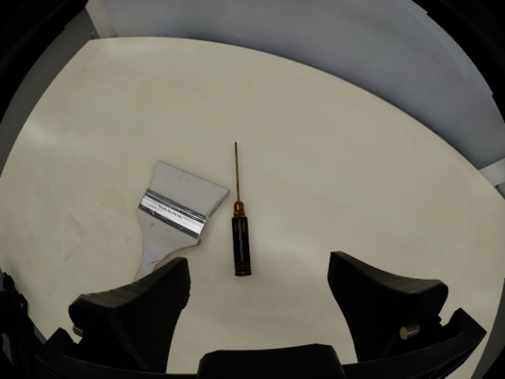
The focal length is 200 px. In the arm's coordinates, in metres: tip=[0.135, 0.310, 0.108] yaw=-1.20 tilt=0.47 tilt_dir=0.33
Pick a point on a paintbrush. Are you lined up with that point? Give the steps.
Paintbrush: at (170, 216)
Going straight down, the gripper lands at: (254, 257)
Error right in the picture ≈ -0.096 m
Error up in the picture ≈ 0.047 m
Picture right, in the arm's axes = (cos(yaw), sin(yaw)) = (cos(-1.20), sin(-1.20)) = (0.362, -0.932)
Picture up, in the arm's axes = (-sin(yaw), cos(yaw)) = (0.932, 0.362)
Move = error right · picture right + error up · picture up = -0.096 · (0.362, -0.932) + 0.047 · (0.932, 0.362) = (0.009, 0.106) m
Goal = tip + move = (0.135, 0.310) + (0.009, 0.106) = (0.144, 0.416) m
Distance to move = √(0.009² + 0.106²) = 0.106 m
Lined up (within 0.02 m)? 0.106 ≥ 0.02, so no
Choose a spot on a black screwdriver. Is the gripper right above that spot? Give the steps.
Black screwdriver: at (239, 215)
Going straight down, the gripper lands at: (254, 257)
Error right in the picture ≈ -0.016 m
Error up in the picture ≈ 0.048 m
Picture right, in the arm's axes = (cos(yaw), sin(yaw)) = (cos(-1.20), sin(-1.20)) = (0.362, -0.932)
Picture up, in the arm's axes = (-sin(yaw), cos(yaw)) = (0.932, 0.362)
Move = error right · picture right + error up · picture up = -0.016 · (0.362, -0.932) + 0.048 · (0.932, 0.362) = (0.039, 0.032) m
Goal = tip + move = (0.135, 0.310) + (0.039, 0.032) = (0.174, 0.342) m
Distance to move = √(0.039² + 0.032²) = 0.050 m
Lined up (within 0.02 m)? 0.050 ≥ 0.02, so no
